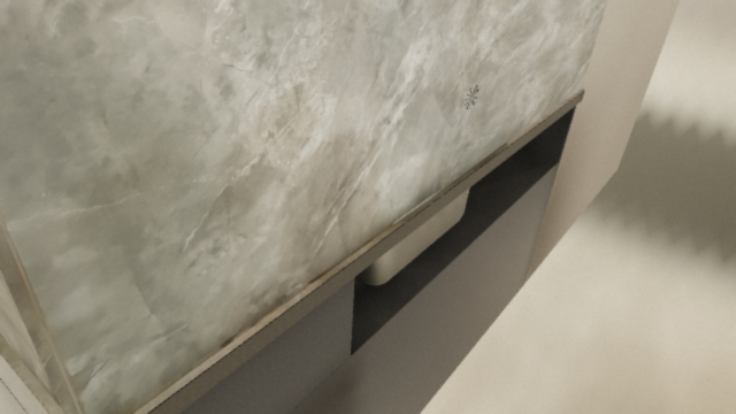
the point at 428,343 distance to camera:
140.7 cm.
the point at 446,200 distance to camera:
108.8 cm.
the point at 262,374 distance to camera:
79.0 cm.
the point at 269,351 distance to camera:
78.1 cm.
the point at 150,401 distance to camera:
61.0 cm.
